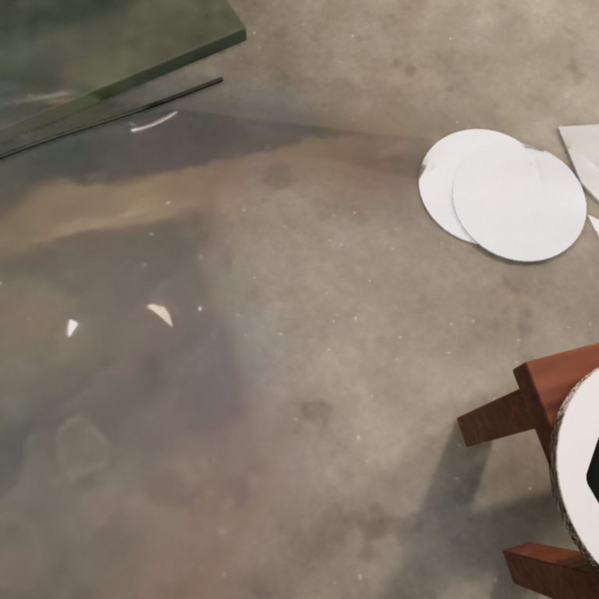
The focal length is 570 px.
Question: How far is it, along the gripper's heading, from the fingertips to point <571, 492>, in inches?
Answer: Approx. 9.9 in.

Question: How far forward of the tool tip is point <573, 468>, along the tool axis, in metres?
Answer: It's 0.264 m.

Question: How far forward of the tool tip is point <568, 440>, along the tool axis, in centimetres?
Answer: Around 28.0 cm forward.

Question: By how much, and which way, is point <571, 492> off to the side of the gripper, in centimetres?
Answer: That's 21.5 cm to the right.

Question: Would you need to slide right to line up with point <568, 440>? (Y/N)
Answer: Y.

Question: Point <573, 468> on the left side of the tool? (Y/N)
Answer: N.

